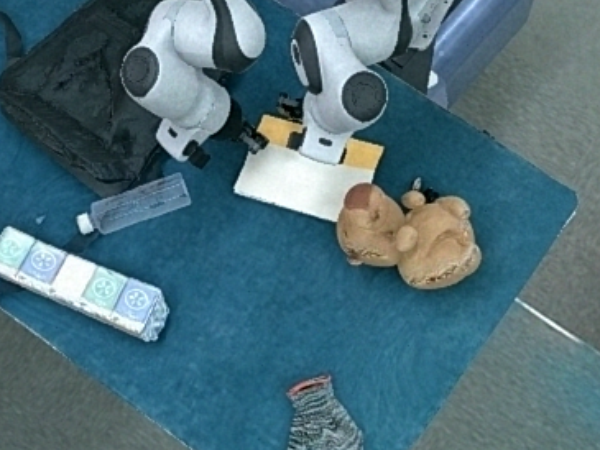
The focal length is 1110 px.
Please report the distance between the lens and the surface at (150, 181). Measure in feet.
6.1 feet

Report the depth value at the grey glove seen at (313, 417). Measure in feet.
5.7 feet

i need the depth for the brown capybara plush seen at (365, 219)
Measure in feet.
5.6 feet

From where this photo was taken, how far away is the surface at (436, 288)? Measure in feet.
5.8 feet

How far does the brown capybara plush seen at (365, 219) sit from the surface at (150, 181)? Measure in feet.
1.3 feet

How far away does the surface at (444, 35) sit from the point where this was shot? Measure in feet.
7.7 feet

